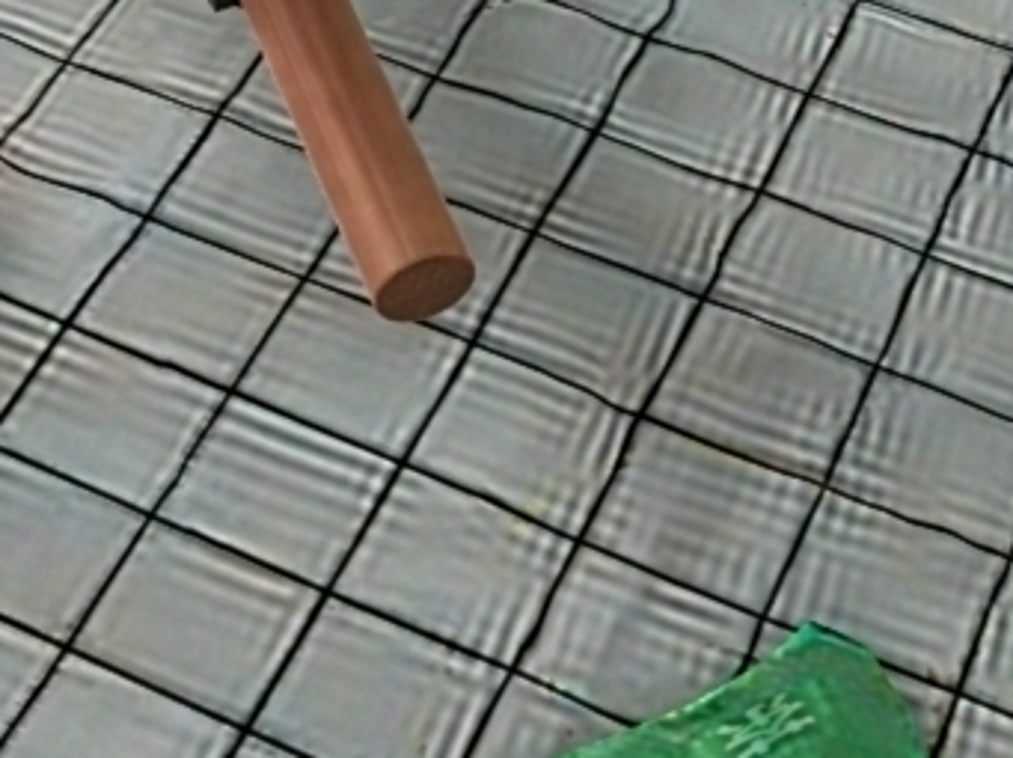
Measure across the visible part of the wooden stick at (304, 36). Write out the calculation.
Physical size ~ 2.5 cm
Endpoints: (264, 55), (355, 12)
Apparent size = sqrt((355 - 264)**2 + (55 - 12)**2) = 101 px
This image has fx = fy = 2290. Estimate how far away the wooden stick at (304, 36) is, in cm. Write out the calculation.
Distance = focal length * physical size / apparent size = 2290 * 2.5 / 101 = 56.7 cm
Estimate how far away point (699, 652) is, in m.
0.531
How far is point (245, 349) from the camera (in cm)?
58.0
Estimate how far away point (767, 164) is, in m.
0.616
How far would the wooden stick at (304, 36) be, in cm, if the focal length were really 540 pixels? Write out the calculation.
Distance = focal length * physical size / apparent size = 540 * 2.5 / 101 = 13.4 cm
